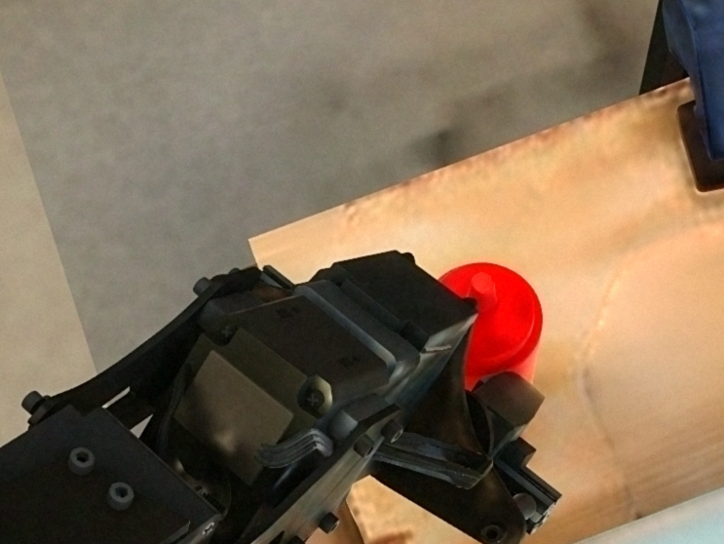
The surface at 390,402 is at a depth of 33.7 cm.
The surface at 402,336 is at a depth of 34.0 cm.
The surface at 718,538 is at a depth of 41.5 cm.
